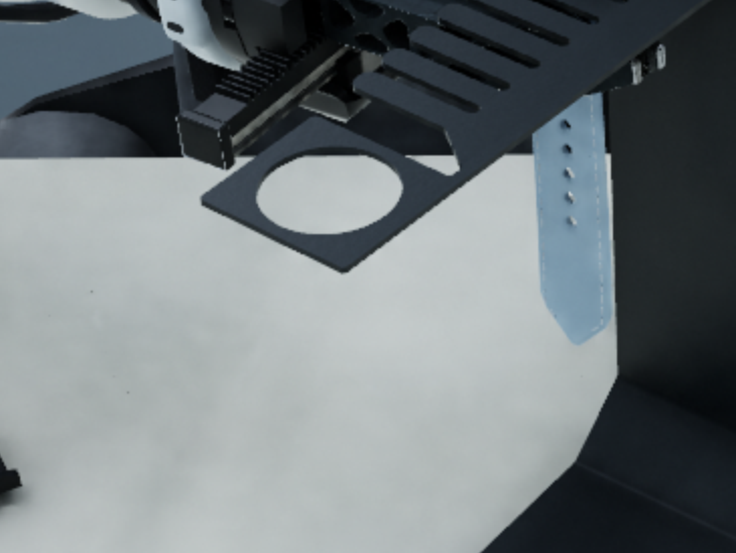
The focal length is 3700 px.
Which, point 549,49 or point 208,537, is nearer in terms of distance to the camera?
point 549,49

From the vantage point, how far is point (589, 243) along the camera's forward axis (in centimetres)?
84.6

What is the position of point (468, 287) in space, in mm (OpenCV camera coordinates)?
(28, 3, 1019)

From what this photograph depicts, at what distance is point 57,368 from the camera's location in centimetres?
101.2

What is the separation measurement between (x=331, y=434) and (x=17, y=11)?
0.137 m

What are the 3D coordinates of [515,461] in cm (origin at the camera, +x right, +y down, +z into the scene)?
(3.8, 4.8, 95.5)

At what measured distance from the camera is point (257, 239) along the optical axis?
3.445 feet

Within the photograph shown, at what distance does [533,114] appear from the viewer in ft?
2.510

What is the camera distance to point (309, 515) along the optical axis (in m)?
0.948

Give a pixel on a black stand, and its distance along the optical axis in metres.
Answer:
[676,434], 0.928 metres

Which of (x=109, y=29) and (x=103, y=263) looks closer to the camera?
(x=103, y=263)

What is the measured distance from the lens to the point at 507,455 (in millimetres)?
958

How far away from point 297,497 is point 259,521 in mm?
13

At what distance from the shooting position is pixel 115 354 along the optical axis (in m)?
1.014

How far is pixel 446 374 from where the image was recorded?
0.988 metres

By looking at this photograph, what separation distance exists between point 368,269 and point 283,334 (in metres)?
0.035

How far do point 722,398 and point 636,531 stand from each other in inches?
1.56

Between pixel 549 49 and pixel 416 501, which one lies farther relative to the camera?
pixel 416 501
